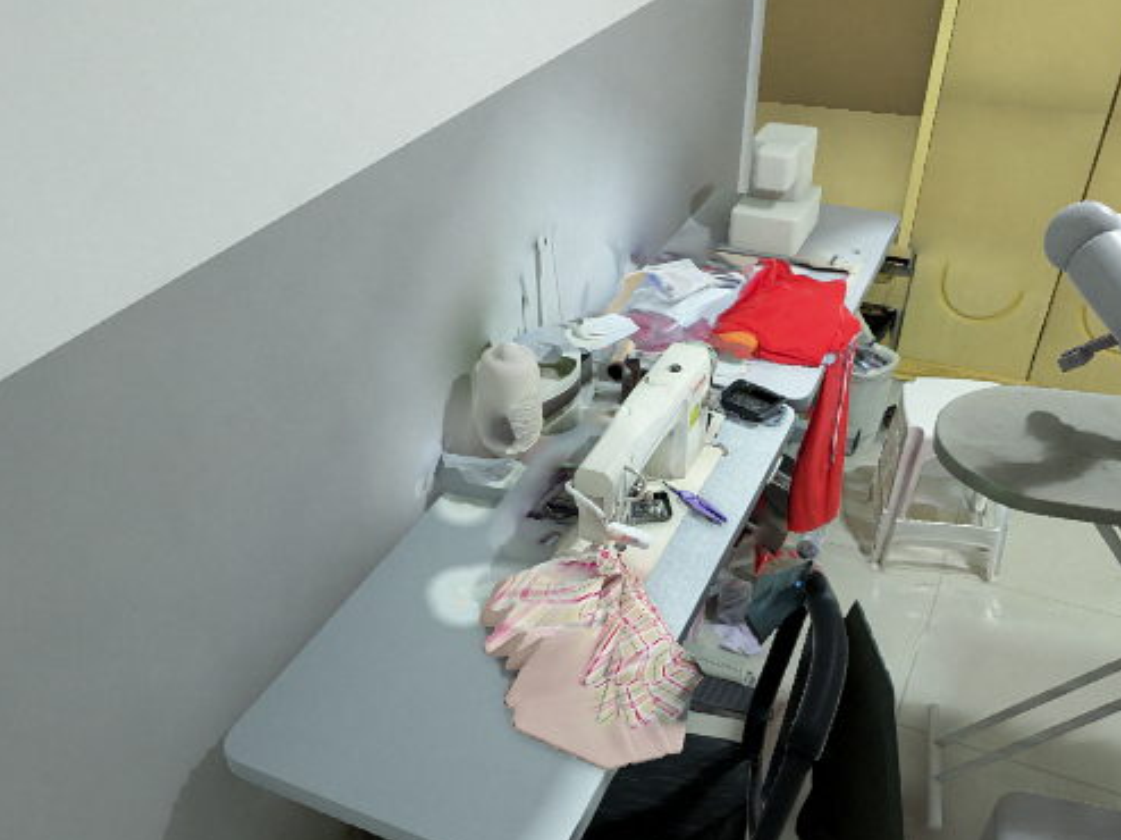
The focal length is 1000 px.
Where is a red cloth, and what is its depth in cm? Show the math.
Position in the image: (772, 318)
Endpoints: (735, 300), (859, 323)
Size in the image = sqrt((859 - 735)^2 + (323 - 300)^2) = 126 px
Real size ≈ 28.4 cm
Distance from the camera = focal length * real size / size in the image = 1000 * 28.4 / 126 = 225.4 cm
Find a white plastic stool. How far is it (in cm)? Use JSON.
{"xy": [913, 407], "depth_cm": 255.1}
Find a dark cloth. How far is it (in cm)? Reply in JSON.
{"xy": [849, 786], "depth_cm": 137.4}
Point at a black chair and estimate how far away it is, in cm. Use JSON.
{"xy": [697, 827], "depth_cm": 160.0}
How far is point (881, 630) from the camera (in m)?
2.542
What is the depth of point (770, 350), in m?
2.129
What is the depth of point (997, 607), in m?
2.595
